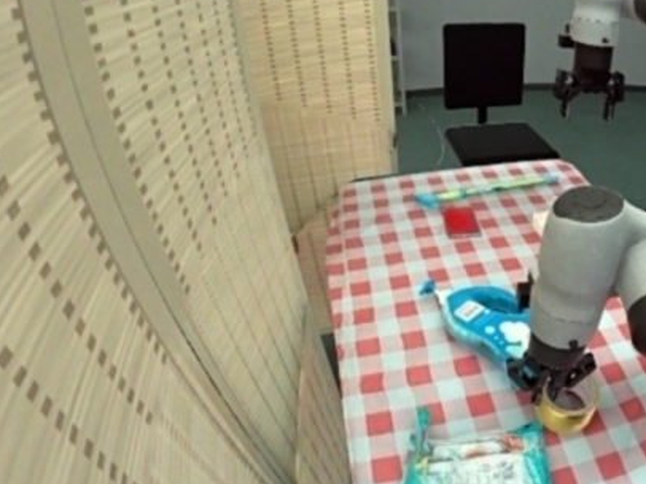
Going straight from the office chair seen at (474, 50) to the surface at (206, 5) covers 172.5 cm.
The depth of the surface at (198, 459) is 41.2 cm.
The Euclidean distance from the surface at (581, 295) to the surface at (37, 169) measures 48.3 cm.
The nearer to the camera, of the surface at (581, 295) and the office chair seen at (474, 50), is the surface at (581, 295).
